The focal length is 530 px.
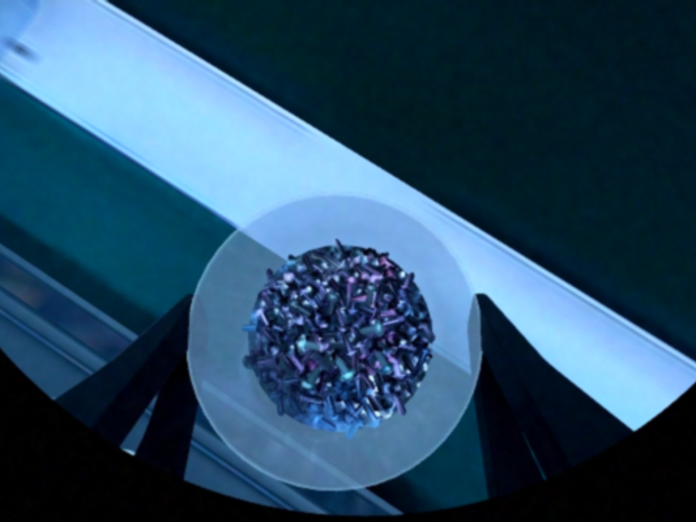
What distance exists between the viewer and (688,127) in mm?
223

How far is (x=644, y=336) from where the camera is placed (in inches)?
7.96

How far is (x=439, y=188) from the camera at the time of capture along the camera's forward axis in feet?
0.724

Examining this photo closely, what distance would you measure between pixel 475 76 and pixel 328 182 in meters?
0.081

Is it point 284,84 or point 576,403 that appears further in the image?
point 284,84

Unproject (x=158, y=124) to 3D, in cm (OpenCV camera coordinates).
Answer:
(-7.8, -5.6, 22.1)

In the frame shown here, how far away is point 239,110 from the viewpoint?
0.221 meters

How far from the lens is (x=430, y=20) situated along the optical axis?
234 millimetres

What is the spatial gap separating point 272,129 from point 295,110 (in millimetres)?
16

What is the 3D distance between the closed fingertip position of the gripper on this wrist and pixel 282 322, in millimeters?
23

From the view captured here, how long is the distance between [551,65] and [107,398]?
218 mm

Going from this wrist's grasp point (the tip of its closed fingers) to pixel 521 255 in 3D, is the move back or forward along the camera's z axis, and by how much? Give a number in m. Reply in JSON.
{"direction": "forward", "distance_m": 0.068}

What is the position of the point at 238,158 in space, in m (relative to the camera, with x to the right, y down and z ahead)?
(-0.045, -0.042, 0.218)

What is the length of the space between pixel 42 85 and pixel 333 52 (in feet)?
0.402

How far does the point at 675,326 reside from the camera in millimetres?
209

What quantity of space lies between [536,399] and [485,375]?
36mm

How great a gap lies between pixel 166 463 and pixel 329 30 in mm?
189

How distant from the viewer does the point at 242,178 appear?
216 mm

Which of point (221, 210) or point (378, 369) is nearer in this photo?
point (378, 369)

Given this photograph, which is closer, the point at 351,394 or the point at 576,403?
the point at 576,403

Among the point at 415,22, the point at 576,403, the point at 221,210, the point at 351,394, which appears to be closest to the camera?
the point at 576,403

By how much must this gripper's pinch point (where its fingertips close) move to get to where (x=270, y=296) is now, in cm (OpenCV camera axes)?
(-2.0, -0.2, 1.6)

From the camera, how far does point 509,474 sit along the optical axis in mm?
119

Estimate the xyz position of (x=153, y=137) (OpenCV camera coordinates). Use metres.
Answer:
(-0.080, -0.051, 0.220)

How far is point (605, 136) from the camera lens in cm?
22.3

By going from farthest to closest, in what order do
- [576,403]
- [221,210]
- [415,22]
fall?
[415,22], [221,210], [576,403]

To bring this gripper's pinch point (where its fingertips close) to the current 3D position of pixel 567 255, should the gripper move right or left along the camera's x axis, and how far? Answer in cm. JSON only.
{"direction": "right", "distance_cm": 9.3}
